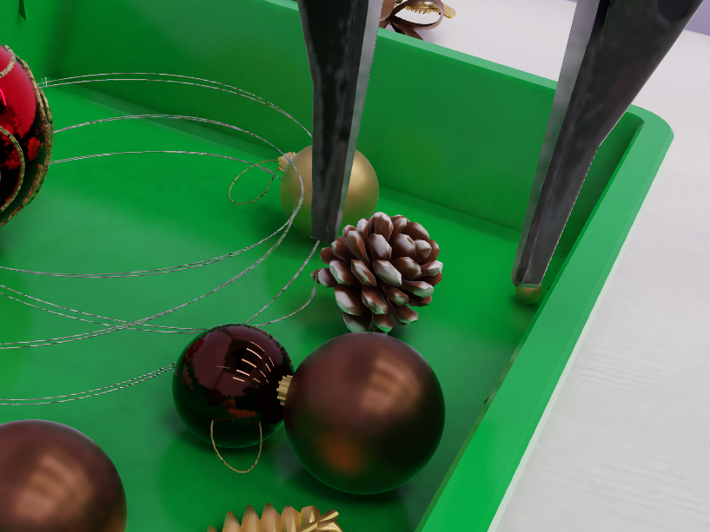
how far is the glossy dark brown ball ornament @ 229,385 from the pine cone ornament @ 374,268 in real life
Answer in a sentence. The distance of the pine cone ornament @ 374,268 from the glossy dark brown ball ornament @ 229,385 is about 83 mm.
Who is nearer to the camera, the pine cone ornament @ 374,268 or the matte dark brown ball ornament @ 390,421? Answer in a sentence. Of the two, the pine cone ornament @ 374,268 and the matte dark brown ball ornament @ 390,421, the one nearest the camera is the matte dark brown ball ornament.
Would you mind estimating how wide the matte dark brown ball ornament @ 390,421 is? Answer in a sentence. A gripper closing on the matte dark brown ball ornament @ 390,421 needs an opening of about 39 mm.
